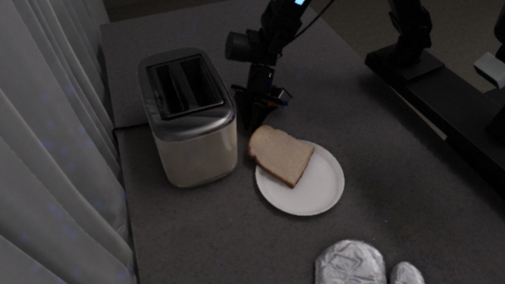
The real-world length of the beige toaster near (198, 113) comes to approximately 30 cm.
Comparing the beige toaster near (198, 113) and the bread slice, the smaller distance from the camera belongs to the beige toaster.
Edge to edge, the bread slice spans 14 cm.
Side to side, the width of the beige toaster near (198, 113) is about 16 cm.
